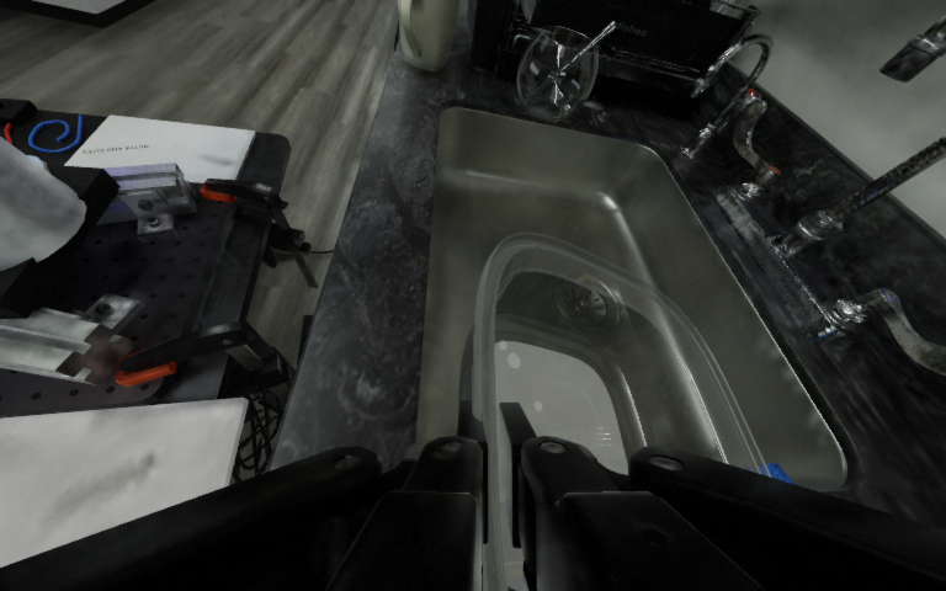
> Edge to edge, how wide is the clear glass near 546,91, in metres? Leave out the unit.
0.117
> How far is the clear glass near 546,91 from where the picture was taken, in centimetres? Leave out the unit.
43.6
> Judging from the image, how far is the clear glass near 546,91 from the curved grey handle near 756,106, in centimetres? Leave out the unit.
29.3
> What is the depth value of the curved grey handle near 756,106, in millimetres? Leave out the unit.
414
